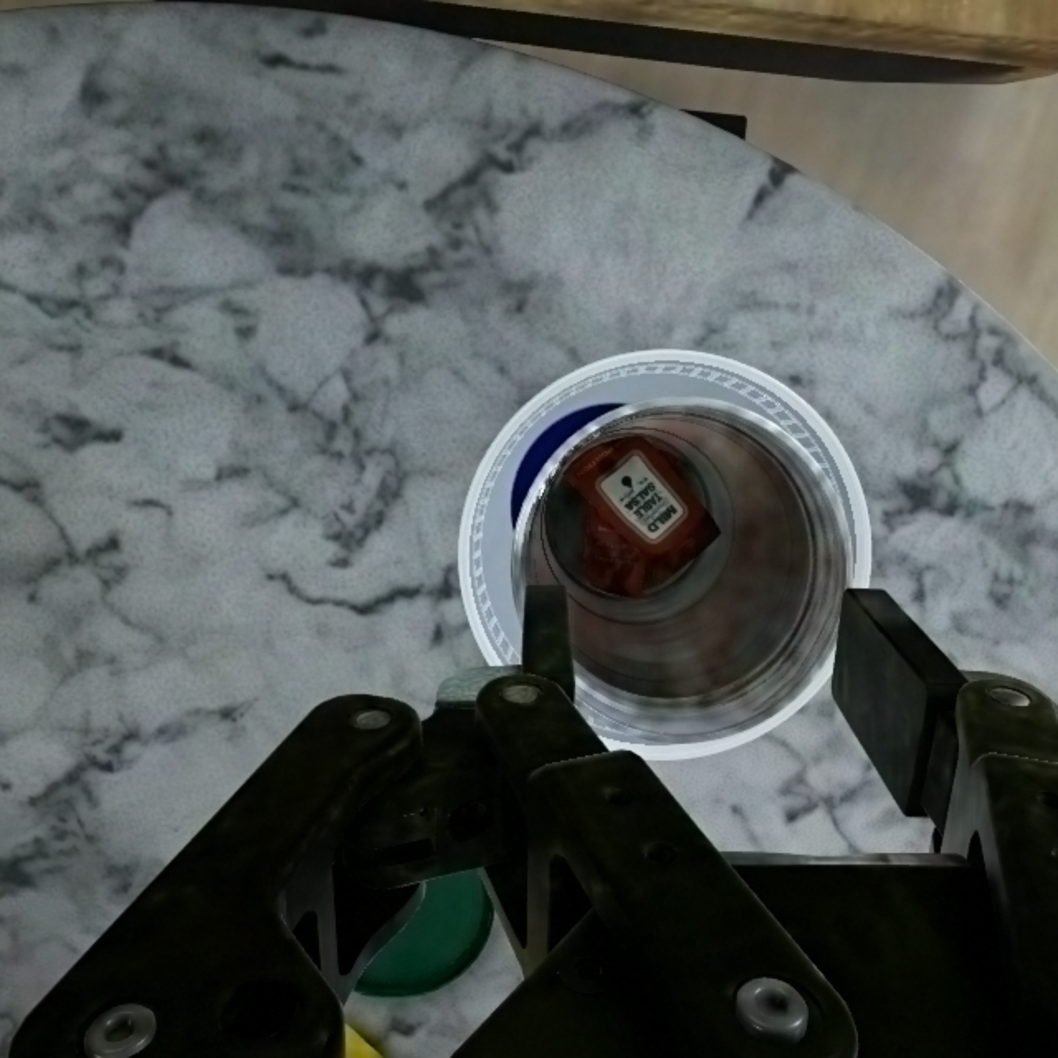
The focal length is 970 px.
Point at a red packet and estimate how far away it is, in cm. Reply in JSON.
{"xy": [683, 531], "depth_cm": 37.4}
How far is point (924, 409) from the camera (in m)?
0.408
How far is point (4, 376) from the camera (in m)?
0.389
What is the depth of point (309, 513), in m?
0.402
